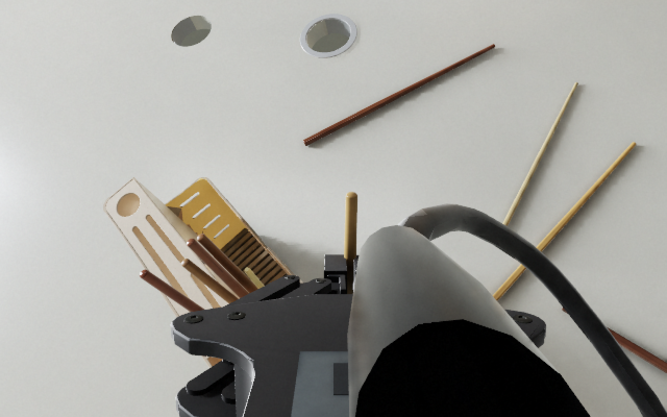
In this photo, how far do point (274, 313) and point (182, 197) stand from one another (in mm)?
316

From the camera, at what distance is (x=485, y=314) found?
0.059 ft

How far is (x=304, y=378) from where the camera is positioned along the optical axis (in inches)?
3.56

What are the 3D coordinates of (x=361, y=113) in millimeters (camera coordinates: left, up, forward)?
(-31, 109, 548)

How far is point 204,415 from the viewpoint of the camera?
4.40 inches

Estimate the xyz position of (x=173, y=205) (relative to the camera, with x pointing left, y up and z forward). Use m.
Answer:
(0.137, 0.002, 0.413)

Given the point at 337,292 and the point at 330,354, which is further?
the point at 337,292

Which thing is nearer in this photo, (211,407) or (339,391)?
(339,391)

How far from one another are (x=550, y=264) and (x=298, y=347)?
5.6 cm

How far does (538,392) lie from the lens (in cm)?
2.0

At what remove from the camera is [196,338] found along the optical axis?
108 mm

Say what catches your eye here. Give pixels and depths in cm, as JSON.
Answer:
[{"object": "pale chopstick", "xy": [544, 145], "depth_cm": 49.2}, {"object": "golden tan chopstick", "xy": [601, 178], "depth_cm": 46.5}, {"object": "brown chopstick", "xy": [312, 139], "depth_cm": 54.5}]

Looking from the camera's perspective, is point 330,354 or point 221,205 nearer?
point 330,354

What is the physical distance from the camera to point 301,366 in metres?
0.095

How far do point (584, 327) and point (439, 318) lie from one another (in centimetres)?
6.3

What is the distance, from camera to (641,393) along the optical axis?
0.222 feet

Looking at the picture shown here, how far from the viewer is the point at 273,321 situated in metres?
0.116

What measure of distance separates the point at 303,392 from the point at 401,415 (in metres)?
0.067
